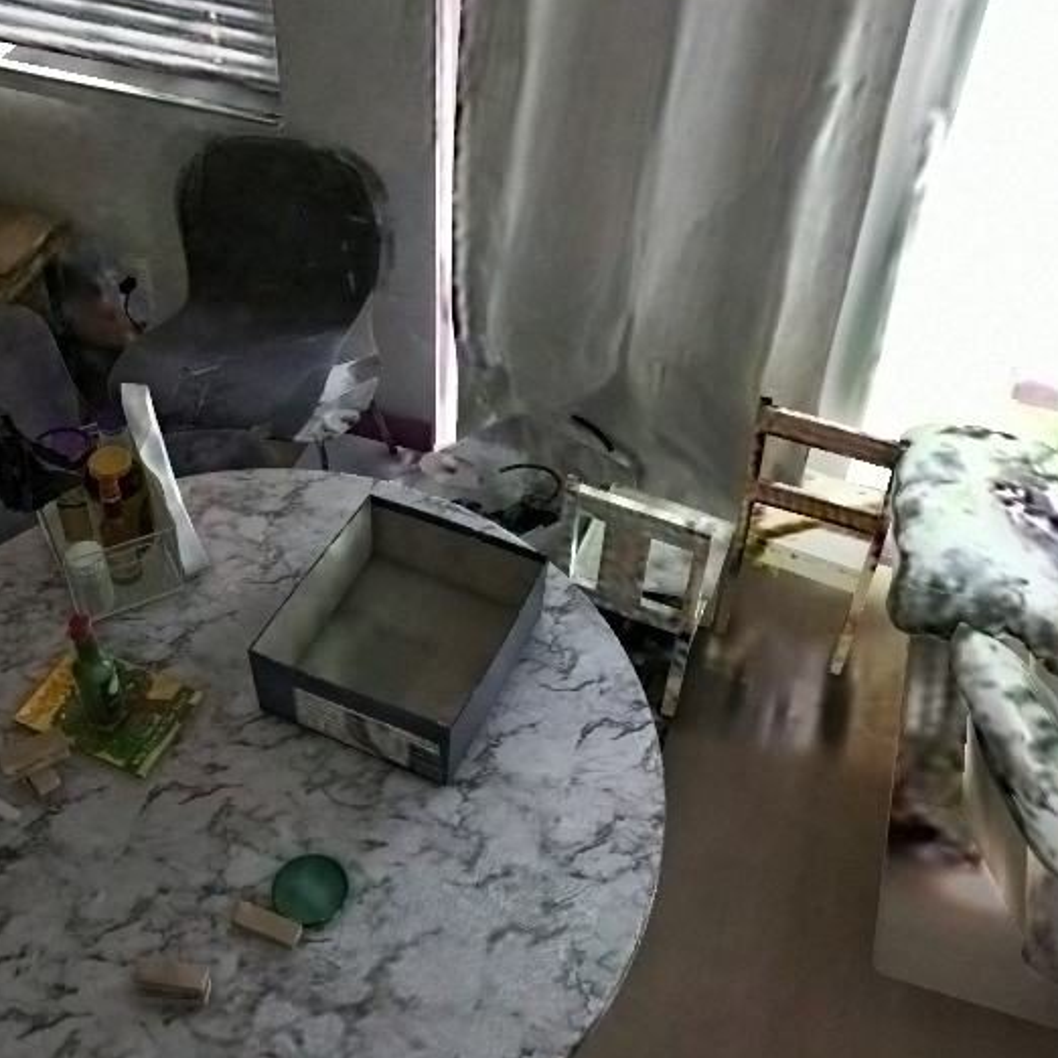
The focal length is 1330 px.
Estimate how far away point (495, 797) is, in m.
1.590
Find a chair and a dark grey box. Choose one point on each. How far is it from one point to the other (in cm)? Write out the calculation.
Chair: at (274, 321), depth: about 276.5 cm
Dark grey box: at (414, 643), depth: about 175.9 cm
Offset across the image: about 60.4 cm
Depth offset = 276.5 - 175.9 = 100.6 cm
Straight-line distance = sqrt(offset across the image^2 + depth offset^2) = sqrt(60.4^2 + 100.6^2) = 117.3 cm
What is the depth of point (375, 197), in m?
2.676
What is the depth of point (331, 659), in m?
1.733
